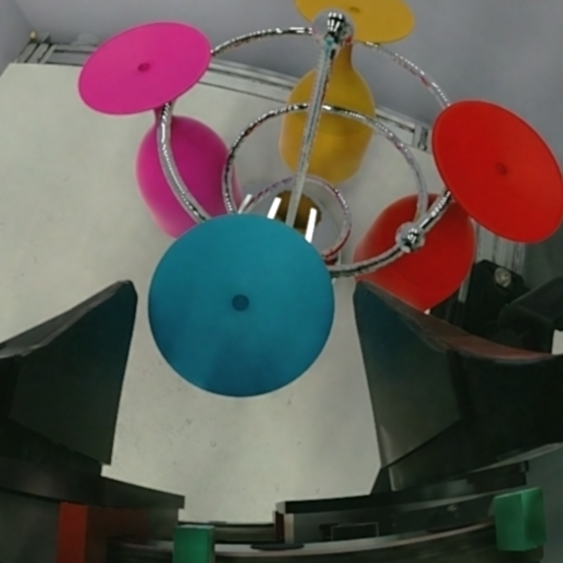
* **the silver round-based rack located at (330, 23) lateral side vs the fingertips:** right
* **side shift to align with the spot at (290, 390) (inches):** right: 1.9
* **closer to TCP (the spot at (269, 90)/the spot at (329, 422)):** spot at (329, 422)
